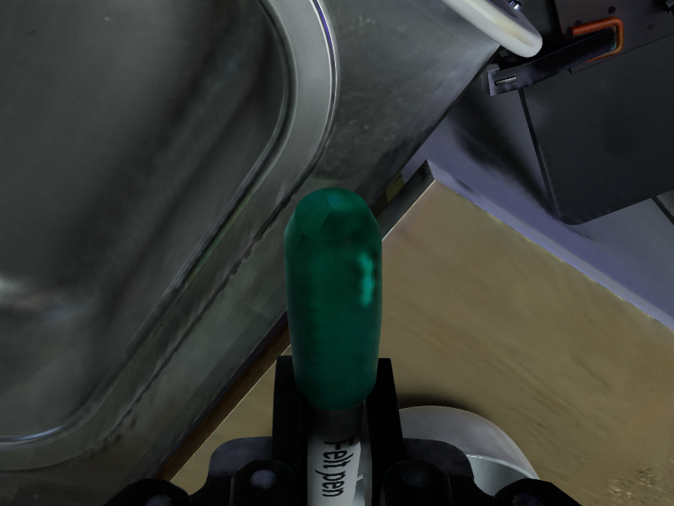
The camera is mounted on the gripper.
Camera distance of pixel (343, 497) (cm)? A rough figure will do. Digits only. 20
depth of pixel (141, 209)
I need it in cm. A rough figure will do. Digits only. 63
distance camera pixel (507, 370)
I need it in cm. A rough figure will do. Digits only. 58
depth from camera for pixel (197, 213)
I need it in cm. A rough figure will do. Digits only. 53
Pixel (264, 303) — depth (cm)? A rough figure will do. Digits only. 52
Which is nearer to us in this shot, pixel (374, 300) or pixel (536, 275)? pixel (374, 300)
